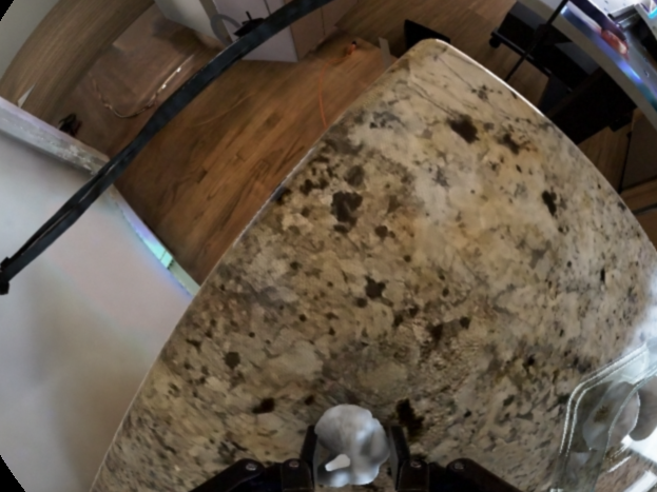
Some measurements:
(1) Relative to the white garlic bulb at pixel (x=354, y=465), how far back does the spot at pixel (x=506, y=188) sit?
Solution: About 4.0 cm
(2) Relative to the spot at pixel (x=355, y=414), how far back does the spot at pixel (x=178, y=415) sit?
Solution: About 3.2 cm
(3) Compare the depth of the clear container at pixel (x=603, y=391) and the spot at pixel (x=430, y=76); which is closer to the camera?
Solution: The clear container at pixel (x=603, y=391)
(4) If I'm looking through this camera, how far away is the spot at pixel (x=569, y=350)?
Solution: About 14.1 cm
